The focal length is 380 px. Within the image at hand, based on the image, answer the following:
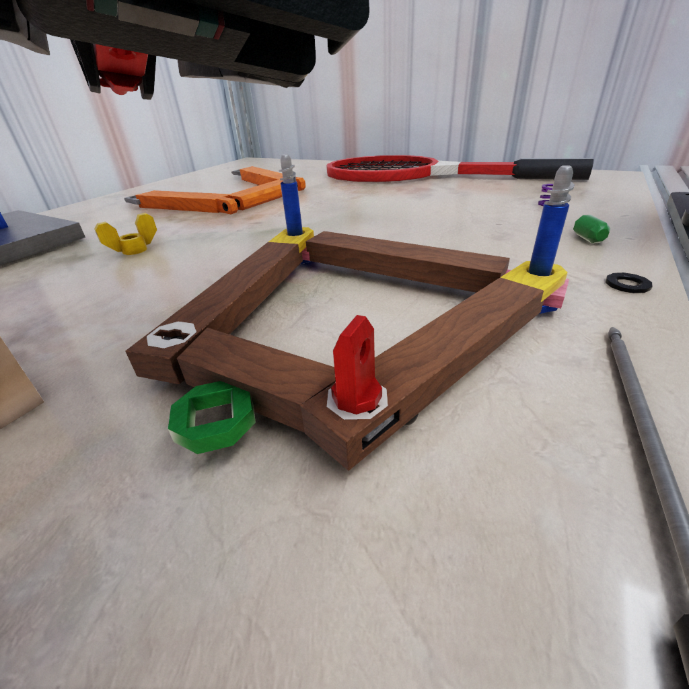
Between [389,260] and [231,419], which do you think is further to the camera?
[389,260]

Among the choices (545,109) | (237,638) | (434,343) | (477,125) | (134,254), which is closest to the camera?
(237,638)

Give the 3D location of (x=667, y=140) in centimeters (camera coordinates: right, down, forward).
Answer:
(45.2, -28.4, 53.7)

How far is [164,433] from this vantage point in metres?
0.172

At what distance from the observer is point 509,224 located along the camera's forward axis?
377 mm

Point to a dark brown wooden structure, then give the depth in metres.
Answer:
(247, 367), 0.168 metres

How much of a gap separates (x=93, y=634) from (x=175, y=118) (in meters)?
0.812

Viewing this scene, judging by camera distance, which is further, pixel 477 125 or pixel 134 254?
pixel 477 125

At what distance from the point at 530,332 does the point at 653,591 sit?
13.7cm

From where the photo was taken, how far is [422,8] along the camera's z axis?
23.25 inches

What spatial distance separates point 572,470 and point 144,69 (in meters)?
0.239

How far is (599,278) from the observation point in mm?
273

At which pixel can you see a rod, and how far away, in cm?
(646, 421), 15.1 cm

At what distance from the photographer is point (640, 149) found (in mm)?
554

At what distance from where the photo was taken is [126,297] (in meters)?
0.287

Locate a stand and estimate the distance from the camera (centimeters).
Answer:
(30, 228), 38.8 centimeters

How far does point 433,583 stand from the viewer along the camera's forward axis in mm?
116

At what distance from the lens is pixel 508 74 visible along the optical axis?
0.582 metres

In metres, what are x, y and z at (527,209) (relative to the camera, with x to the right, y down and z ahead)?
(0.196, -0.145, 0.413)

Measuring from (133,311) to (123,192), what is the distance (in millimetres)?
429

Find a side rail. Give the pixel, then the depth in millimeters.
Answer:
(512, 304), 201 millimeters
